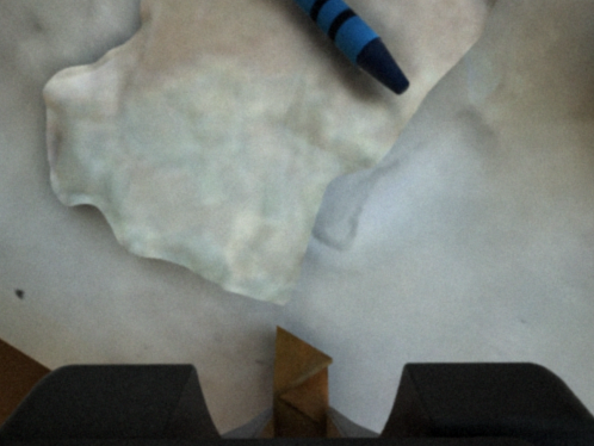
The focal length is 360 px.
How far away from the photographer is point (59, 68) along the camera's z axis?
12.9cm

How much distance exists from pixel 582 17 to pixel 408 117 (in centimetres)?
9.6

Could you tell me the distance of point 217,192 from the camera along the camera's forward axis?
103mm

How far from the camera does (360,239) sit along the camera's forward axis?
0.145m

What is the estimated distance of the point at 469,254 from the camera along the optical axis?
147 mm

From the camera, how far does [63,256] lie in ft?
0.482

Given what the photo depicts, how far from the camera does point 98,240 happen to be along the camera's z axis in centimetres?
14.5

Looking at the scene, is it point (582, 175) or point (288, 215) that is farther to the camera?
point (582, 175)

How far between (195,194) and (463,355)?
0.442ft

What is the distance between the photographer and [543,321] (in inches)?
6.10

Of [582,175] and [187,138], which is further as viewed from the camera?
[582,175]

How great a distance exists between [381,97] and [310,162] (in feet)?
0.079

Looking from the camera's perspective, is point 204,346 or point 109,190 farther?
point 204,346

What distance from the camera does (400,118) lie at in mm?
87

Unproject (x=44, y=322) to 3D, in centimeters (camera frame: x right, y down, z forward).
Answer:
(-10.8, 4.3, 15.4)

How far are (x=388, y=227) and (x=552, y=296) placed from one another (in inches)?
3.08

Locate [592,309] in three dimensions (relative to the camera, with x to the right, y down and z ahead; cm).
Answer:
(12.7, 3.7, 15.4)
